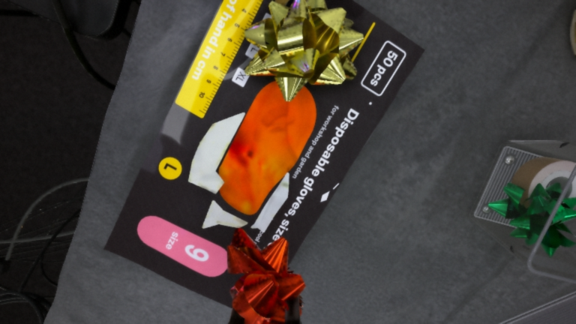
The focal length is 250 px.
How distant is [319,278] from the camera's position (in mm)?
267

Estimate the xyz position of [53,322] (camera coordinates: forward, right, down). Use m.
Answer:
(0.269, -0.248, 0.170)

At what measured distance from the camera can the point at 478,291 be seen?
27.5cm

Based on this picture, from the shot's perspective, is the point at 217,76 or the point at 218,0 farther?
the point at 218,0

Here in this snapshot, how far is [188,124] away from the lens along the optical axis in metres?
0.173

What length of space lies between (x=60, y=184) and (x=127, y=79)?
1053 mm

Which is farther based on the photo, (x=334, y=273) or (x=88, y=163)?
(x=88, y=163)

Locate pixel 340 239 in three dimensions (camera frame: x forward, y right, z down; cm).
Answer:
(25.9, 5.4, 7.9)

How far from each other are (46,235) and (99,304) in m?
1.061

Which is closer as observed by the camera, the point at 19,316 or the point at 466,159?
the point at 466,159

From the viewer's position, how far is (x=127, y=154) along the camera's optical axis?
0.771 ft

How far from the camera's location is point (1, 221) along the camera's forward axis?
39.05 inches

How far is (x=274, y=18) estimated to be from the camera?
0.485 feet

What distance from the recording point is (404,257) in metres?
0.264

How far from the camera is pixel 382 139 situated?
238mm

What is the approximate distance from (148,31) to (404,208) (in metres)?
0.283

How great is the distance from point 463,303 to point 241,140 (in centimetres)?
29.3
